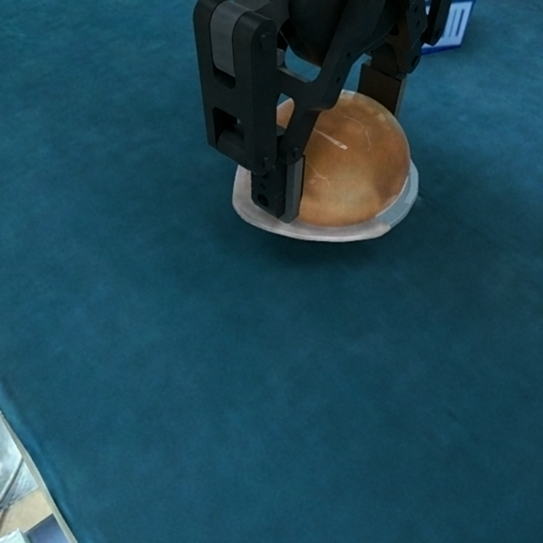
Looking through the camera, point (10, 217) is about 11.9 inches away.
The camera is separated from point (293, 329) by 10.2 inches.
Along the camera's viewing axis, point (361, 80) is 11.0 inches out.
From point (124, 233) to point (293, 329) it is 4.1 inches.
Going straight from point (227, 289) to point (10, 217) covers 5.0 inches.
